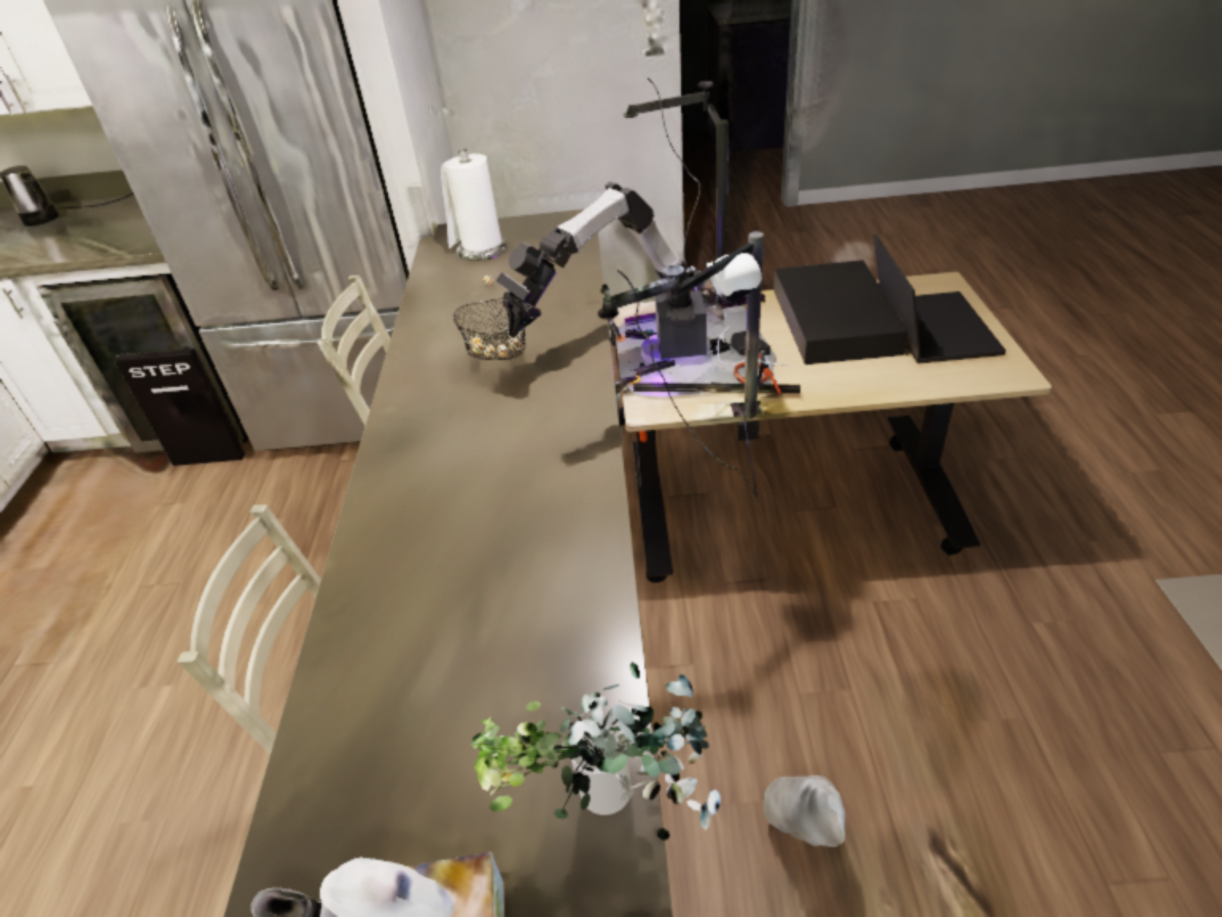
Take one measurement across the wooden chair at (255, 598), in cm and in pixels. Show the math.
Physical span: about 42.5 cm
Edge pixels: (224, 708), (278, 520)
Span in pixels = sqrt((278 - 224)^2 + (708 - 520)^2) = 196 px
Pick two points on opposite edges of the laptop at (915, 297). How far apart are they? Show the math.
Physical span: about 44.4 cm
Edge pixels: (875, 246), (964, 359)
Span in pixels = sqrt((964 - 875)^2 + (359 - 246)^2) = 144 px
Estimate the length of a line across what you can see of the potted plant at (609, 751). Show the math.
Physical span: about 31.7 cm
Edge pixels: (474, 768), (706, 740)
Span in pixels = sqrt((706 - 474)^2 + (768 - 740)^2) = 234 px
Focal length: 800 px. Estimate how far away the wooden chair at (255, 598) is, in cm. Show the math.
Distance = focal length * physical span / span in pixels = 800 * 42.5 / 196 = 173.5 cm
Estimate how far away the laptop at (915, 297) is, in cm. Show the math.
Distance = focal length * physical span / span in pixels = 800 * 44.4 / 144 = 246.7 cm
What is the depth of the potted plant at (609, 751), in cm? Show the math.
Distance = focal length * physical span / span in pixels = 800 * 31.7 / 234 = 108.4 cm
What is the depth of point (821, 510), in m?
2.969
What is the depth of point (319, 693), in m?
1.439
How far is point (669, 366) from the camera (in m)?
2.439
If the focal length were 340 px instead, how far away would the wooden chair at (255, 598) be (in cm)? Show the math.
Distance = focal length * physical span / span in pixels = 340 * 42.5 / 196 = 73.7 cm
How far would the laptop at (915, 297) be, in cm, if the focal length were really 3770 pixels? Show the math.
Distance = focal length * physical span / span in pixels = 3770 * 44.4 / 144 = 1162.4 cm
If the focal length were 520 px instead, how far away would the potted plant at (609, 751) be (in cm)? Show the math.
Distance = focal length * physical span / span in pixels = 520 * 31.7 / 234 = 70.4 cm
